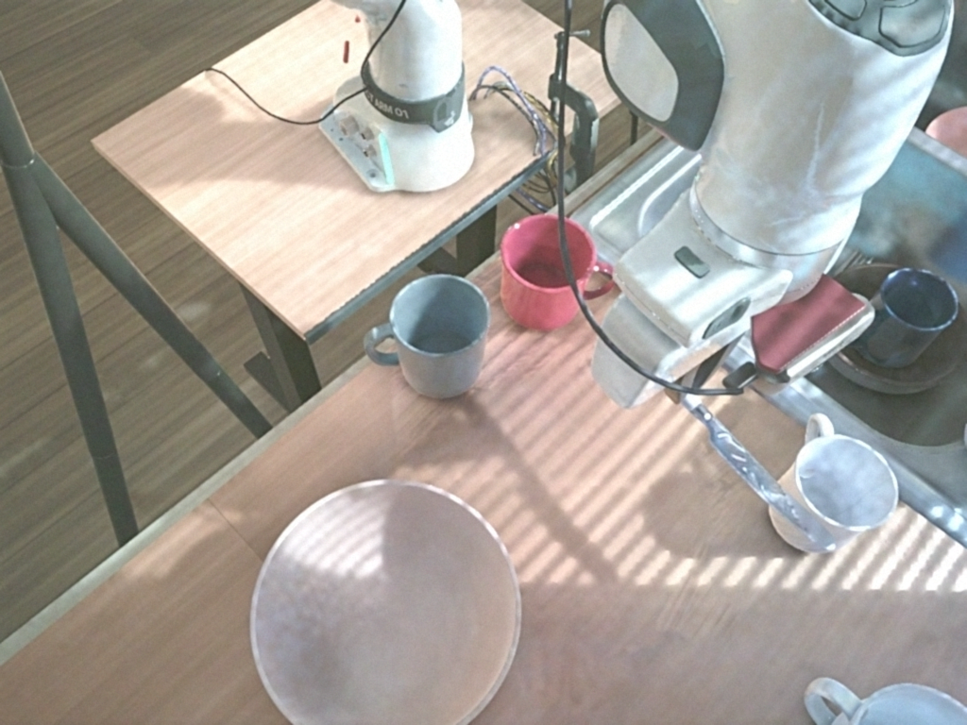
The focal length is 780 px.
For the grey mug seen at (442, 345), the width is 3.9 inches.
